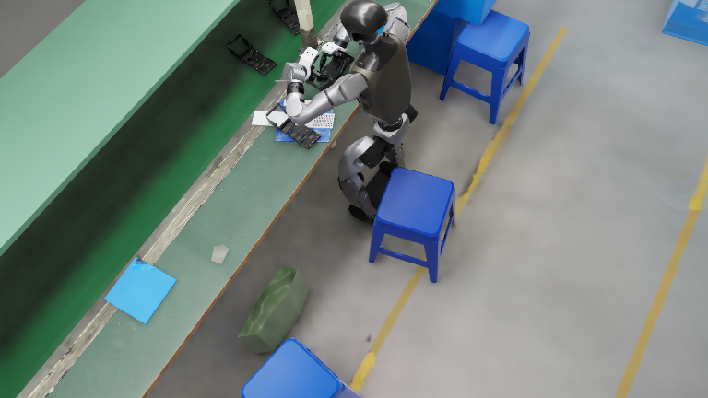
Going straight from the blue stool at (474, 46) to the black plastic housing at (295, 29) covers 0.9 metres.
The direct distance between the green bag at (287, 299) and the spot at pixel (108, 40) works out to 1.2 metres.
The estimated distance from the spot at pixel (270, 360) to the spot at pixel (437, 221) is 0.8 metres.
